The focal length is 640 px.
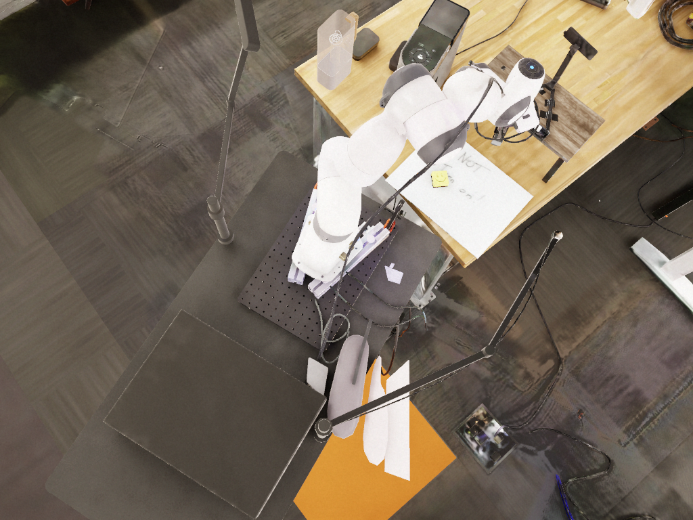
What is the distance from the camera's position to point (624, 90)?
2.287 metres

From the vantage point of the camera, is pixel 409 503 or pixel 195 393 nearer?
pixel 195 393

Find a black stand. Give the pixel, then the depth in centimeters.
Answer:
(580, 42), 186.8 centimeters

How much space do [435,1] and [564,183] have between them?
0.732 metres

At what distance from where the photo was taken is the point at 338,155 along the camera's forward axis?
57.25 inches

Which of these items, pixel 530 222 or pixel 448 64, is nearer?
pixel 448 64

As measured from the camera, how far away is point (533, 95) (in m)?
1.648

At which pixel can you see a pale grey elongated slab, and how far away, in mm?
[348,368], 1791 mm

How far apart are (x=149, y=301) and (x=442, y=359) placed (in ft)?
4.152

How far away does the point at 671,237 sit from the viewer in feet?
9.602

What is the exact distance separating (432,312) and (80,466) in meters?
1.531

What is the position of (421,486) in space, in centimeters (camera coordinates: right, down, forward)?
(29.9, 89.7, 253.6)

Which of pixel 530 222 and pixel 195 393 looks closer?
pixel 195 393

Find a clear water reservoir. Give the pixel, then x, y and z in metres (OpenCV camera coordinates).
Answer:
(337, 57), at (-0.029, -0.651, 2.064)

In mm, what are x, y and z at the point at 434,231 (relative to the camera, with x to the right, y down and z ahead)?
(289, -94, 2098)

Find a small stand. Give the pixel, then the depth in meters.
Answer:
(578, 118), 2.013 meters

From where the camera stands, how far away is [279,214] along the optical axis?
1998 millimetres

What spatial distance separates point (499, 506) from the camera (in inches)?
99.53

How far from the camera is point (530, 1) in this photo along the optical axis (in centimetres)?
238.7

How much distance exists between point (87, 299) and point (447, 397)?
156.4cm

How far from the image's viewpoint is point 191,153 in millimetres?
2933
